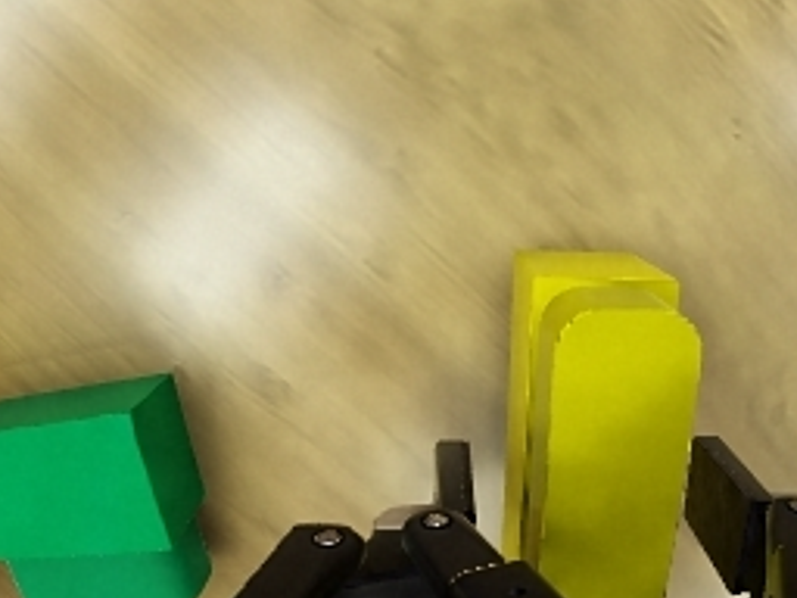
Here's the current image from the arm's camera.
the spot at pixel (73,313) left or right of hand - left
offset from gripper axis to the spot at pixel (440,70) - 0.034 m to the left / 0.096 m up
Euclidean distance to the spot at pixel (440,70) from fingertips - 0.104 m
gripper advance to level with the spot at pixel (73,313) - 0.024 m
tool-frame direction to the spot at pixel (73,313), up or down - up
